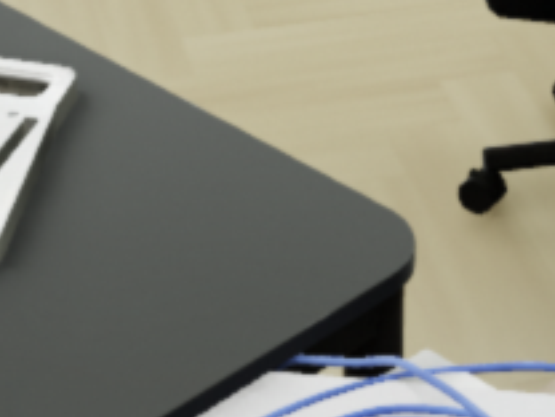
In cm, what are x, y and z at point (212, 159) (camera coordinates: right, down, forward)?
(-4.6, -3.5, 128.8)

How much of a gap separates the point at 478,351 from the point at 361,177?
42.2cm

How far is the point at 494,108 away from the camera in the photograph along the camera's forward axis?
9.052ft

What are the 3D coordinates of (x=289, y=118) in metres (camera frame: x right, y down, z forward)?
(0.018, -0.134, 2.750)

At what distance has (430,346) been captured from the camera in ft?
7.505

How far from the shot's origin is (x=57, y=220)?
123.0cm

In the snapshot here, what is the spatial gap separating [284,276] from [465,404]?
0.165m

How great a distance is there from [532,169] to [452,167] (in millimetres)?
114

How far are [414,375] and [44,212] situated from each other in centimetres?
28.7

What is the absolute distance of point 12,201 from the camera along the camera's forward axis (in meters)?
1.214

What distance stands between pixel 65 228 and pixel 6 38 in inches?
10.78

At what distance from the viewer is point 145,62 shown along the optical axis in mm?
2905

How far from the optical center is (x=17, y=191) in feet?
4.017

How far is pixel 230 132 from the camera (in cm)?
131.6

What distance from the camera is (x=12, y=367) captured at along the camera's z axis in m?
1.101

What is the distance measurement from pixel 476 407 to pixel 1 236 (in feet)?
1.093

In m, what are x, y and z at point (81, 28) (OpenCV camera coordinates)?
(-0.320, -0.294, 3.006)

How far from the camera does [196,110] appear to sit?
4.405 feet
